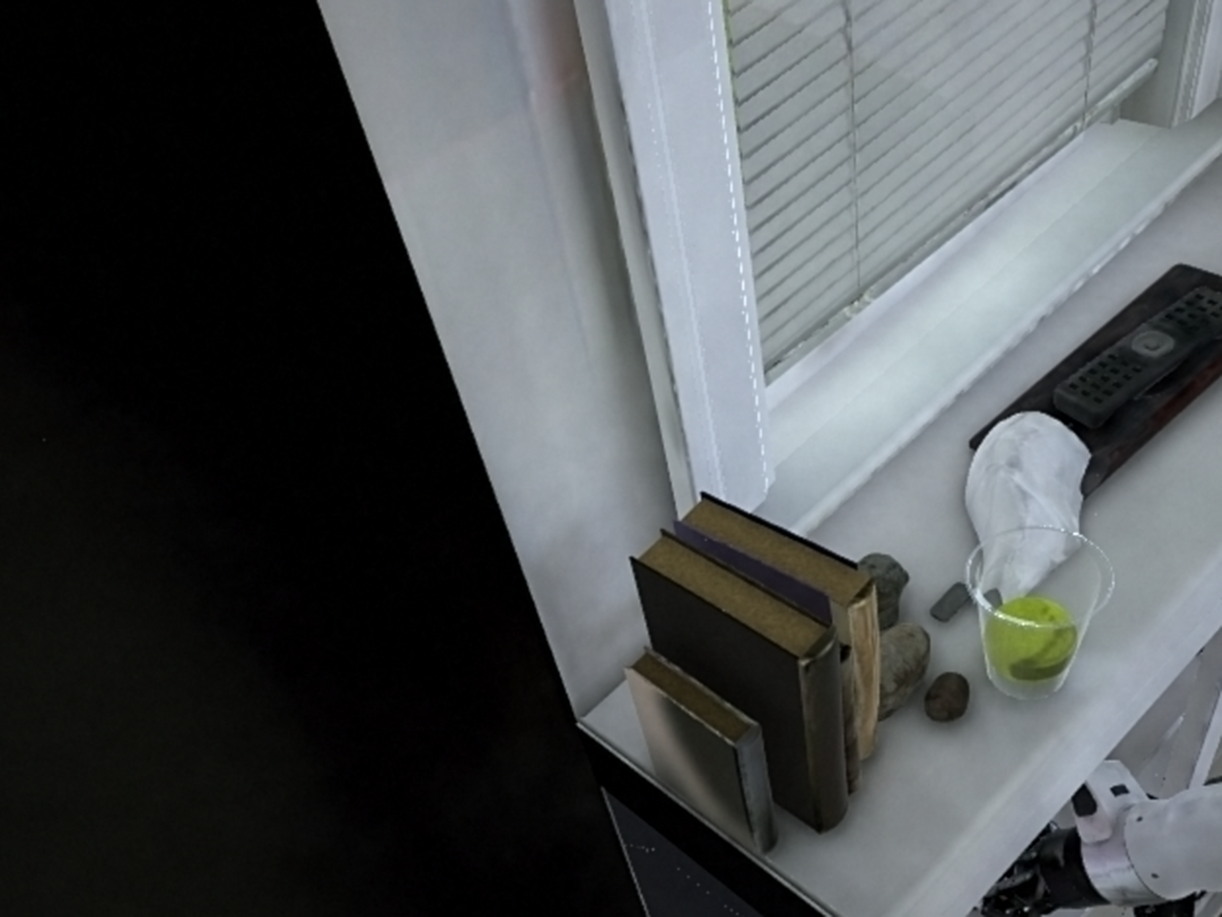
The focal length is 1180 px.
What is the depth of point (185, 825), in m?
0.734
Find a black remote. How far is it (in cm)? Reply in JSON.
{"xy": [1103, 375], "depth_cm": 104.1}
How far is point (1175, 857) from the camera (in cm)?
97.7
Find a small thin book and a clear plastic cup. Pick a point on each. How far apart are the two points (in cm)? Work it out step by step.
Small thin book: at (735, 778), depth ~ 78.2 cm
Clear plastic cup: at (1033, 671), depth ~ 85.0 cm
Gap in the image plane ~ 23.7 cm
Depth gap = 85.0 - 78.2 = 6.8 cm
Total distance = sqrt(gap in the image plane**2 + depth gap**2) = sqrt(23.7**2 + 6.8**2) = 24.7 cm
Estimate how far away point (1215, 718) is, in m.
1.205
